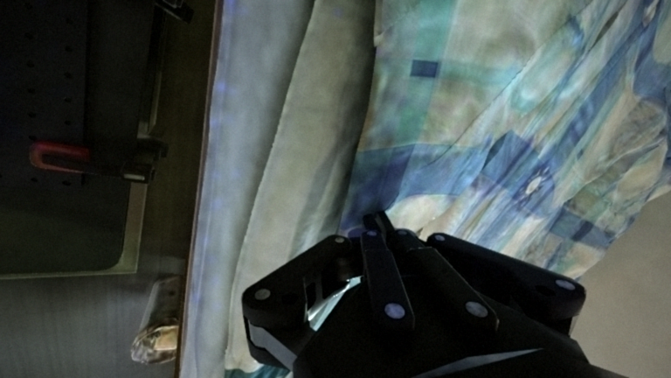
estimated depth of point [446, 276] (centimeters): 8.5
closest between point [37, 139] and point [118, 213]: point [37, 139]
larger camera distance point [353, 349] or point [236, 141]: point [236, 141]
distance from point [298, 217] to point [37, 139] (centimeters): 32.0
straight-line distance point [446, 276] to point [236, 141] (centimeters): 15.6
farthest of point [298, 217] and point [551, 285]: point [298, 217]
